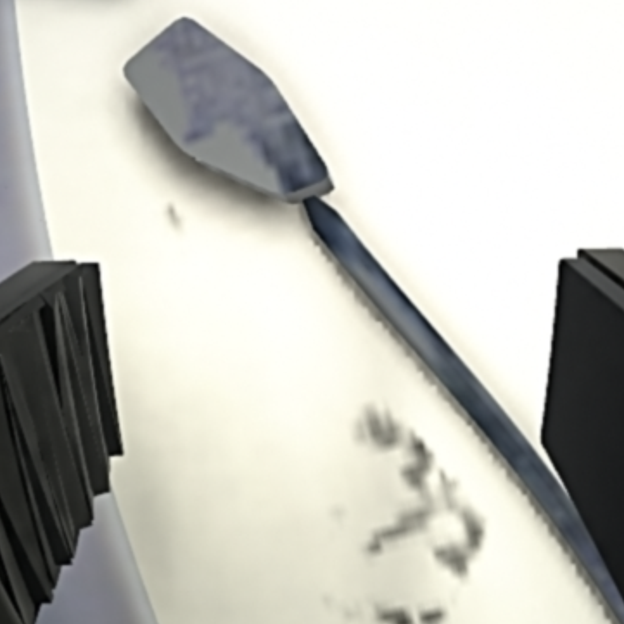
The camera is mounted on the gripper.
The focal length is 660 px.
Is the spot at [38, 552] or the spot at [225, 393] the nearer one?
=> The spot at [38, 552]
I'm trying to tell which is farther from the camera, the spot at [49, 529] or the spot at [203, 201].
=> The spot at [203, 201]
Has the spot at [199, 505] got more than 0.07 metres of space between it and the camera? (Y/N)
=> Y
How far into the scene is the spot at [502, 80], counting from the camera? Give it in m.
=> 0.165 metres
